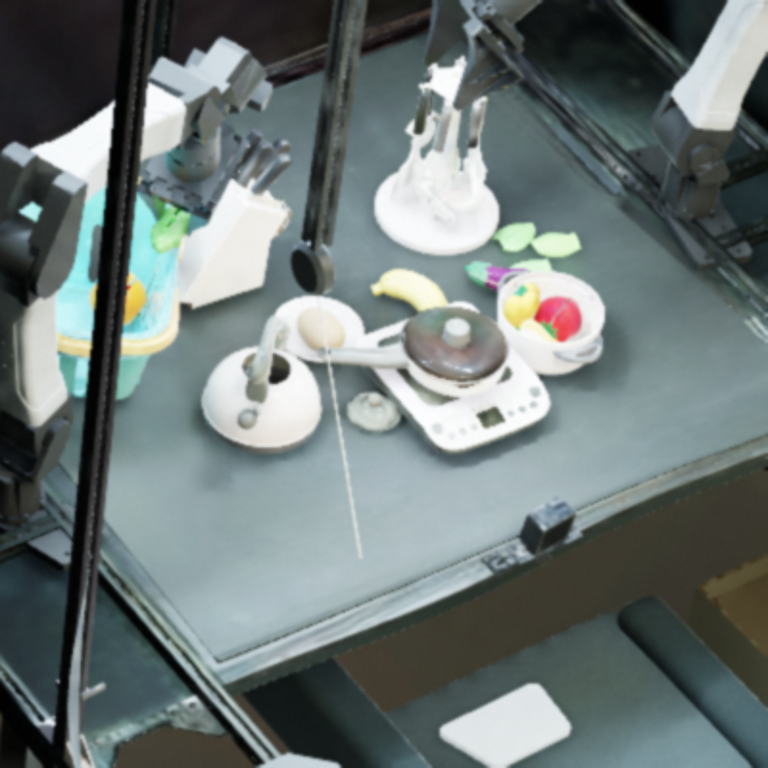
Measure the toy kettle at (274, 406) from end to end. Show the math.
Physical size ≈ 12.2 cm
Edge pixels: (229, 355), (305, 441)
Apparent size = √((305 − 229)² + (441 − 355)²) = 115 px
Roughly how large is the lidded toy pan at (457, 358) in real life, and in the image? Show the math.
Physical size ≈ 11.5 cm
Edge pixels: (401, 344), (508, 344)
Apparent size = 508 − 401 = 107 px
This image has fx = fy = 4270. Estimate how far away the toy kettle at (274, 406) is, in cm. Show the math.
Distance = focal length × physical size / apparent size = 4270 × 12.2 / 115 = 453.0 cm
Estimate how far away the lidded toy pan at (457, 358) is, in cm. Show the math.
Distance = focal length × physical size / apparent size = 4270 × 11.5 / 107 = 458.9 cm
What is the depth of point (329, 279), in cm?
369.1
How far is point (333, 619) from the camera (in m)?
4.34
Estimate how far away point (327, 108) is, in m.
3.58
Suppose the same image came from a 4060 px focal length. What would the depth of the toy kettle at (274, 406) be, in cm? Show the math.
Distance = focal length × physical size / apparent size = 4060 × 12.2 / 115 = 430.7 cm
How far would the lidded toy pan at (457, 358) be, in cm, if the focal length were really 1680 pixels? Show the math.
Distance = focal length × physical size / apparent size = 1680 × 11.5 / 107 = 180.6 cm
